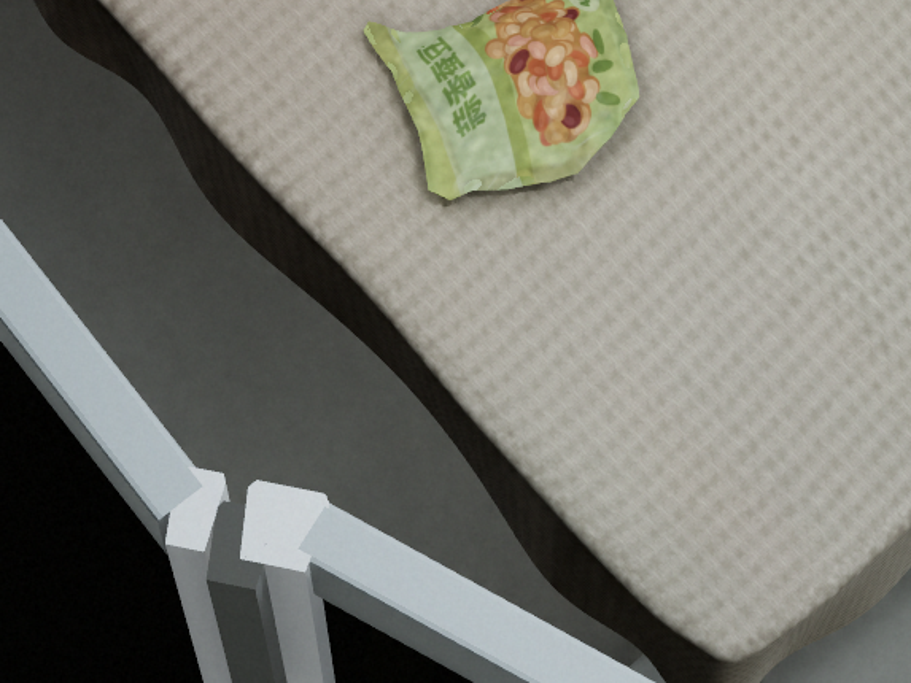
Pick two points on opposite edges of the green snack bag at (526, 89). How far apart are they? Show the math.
Physical span ≈ 10.6 cm
Edge pixels: (408, 110), (634, 70)
Span in pixels = √((634 − 408)² + (110 − 70)²) = 230 px
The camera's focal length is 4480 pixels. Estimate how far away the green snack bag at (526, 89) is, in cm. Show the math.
Distance = focal length × physical span ÷ span in pixels = 4480 × 10.6 ÷ 230 = 206.5 cm
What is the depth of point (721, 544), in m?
2.017
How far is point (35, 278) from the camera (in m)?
0.987
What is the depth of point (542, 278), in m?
2.051
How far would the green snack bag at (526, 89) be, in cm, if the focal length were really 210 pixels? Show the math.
Distance = focal length × physical span ÷ span in pixels = 210 × 10.6 ÷ 230 = 9.7 cm
